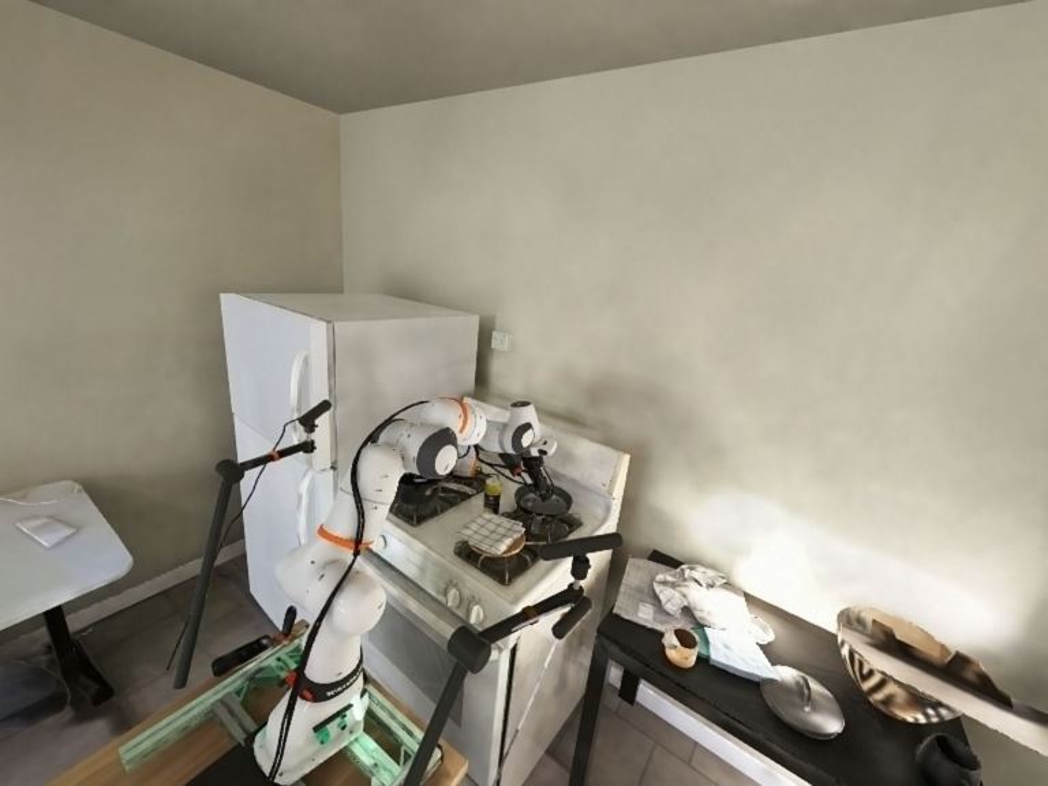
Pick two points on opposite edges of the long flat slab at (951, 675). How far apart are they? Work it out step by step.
Actual span: about 13.3 cm
Endpoints: (938, 700), (963, 653)
Span in the image = sqrt((963 - 938)^2 + (700 - 653)^2) = 53 px
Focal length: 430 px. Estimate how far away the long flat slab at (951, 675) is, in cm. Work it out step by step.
Depth = focal length * actual span / span in the image = 430 * 13.3 / 53 = 107.9 cm
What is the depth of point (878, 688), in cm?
107.5
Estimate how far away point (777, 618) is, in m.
1.417
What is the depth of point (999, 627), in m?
1.155
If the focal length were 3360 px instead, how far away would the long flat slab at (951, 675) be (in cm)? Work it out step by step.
Depth = focal length * actual span / span in the image = 3360 * 13.3 / 53 = 843.2 cm
